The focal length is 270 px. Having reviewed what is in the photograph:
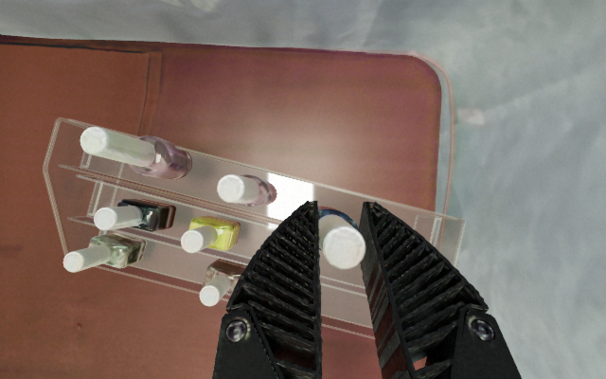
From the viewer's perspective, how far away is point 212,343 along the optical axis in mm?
280

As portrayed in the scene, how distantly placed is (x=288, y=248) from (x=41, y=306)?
344 millimetres

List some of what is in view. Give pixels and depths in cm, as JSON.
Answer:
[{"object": "pale green nail polish bottle", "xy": [121, 255], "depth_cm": 23.7}, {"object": "mauve nail polish bottle", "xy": [181, 159], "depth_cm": 20.6}]

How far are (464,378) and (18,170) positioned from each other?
41.0 centimetres

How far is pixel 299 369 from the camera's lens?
0.204ft

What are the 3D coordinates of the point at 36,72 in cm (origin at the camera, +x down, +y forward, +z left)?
(-12.5, 28.9, 28.5)

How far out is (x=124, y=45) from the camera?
0.290 m

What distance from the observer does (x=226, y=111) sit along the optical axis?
0.945 feet

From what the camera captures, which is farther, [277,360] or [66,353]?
[66,353]

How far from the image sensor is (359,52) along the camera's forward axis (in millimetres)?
290

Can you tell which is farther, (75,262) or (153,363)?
(153,363)

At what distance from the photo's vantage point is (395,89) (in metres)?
0.289

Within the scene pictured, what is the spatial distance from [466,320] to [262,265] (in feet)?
0.188

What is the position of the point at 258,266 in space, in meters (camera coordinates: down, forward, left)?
(0.024, 0.084, 0.014)

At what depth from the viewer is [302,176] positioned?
286 mm

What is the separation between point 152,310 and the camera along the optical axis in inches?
11.07

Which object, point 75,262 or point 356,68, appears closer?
point 75,262

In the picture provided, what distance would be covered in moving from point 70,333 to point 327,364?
268 mm
